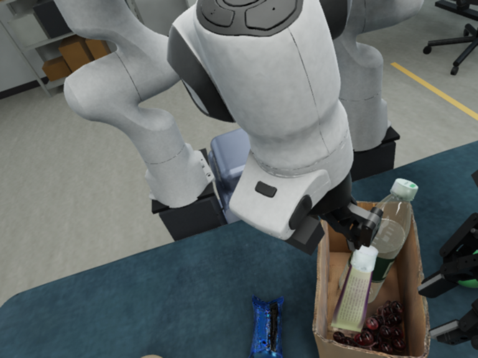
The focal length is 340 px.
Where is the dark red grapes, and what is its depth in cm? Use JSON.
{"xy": [389, 312], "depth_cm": 55.0}
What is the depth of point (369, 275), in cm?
50.9
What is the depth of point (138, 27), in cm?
63.6
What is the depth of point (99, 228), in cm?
200.1
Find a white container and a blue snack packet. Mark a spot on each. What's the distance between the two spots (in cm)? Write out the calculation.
White container: at (348, 301), depth ≈ 53.3 cm
Blue snack packet: at (271, 339), depth ≈ 55.3 cm
Difference in the image plane ≈ 13.8 cm
Depth difference = 55.3 - 53.3 = 2.0 cm
Distance = √(difference in the image plane² + depth difference²) = √(13.8² + 2.0²) = 13.9 cm
